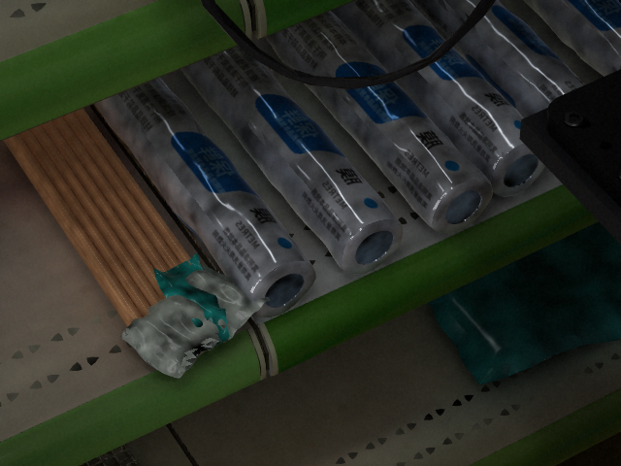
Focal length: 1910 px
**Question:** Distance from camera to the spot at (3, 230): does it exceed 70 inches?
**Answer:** No

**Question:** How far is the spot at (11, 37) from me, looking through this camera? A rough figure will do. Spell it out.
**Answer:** Thirty-five inches

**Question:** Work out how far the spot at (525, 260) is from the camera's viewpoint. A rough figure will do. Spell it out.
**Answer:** Fifty-nine inches

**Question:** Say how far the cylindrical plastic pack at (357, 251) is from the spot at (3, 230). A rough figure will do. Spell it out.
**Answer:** Nine inches

